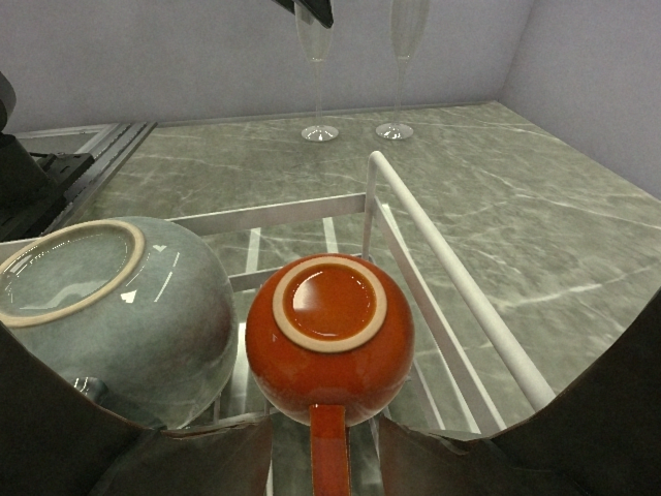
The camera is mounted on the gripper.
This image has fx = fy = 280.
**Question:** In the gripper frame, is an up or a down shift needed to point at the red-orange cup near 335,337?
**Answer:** up

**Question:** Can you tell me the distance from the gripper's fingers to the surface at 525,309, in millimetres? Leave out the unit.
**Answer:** 220

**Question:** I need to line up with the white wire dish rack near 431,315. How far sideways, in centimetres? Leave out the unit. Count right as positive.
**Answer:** 4.4

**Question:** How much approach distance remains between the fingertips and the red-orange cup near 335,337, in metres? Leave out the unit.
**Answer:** 0.022

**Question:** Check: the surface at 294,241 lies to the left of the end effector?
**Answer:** Yep.

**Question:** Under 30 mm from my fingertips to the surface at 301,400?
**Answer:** Yep.

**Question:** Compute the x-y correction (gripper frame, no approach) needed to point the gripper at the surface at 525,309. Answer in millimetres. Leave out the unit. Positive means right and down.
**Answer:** 166, 31

